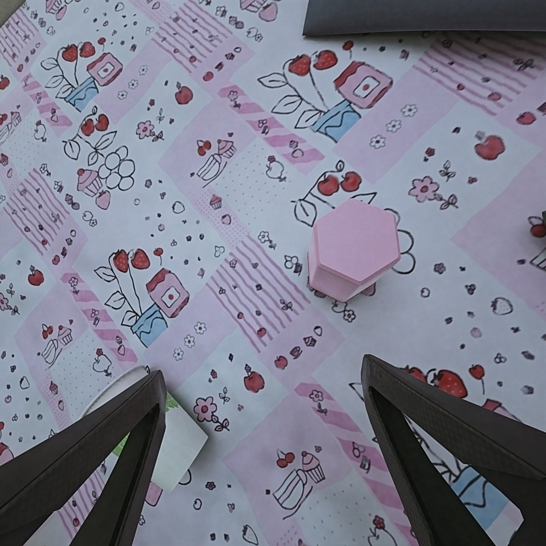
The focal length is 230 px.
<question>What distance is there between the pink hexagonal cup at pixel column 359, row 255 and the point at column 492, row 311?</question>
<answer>170mm</answer>
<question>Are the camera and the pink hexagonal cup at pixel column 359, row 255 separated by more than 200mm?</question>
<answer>No</answer>
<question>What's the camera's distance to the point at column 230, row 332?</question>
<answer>257mm</answer>
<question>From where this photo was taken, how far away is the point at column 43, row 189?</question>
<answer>329mm</answer>
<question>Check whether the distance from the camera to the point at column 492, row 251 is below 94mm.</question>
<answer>No</answer>
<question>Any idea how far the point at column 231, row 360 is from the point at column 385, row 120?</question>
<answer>315mm</answer>
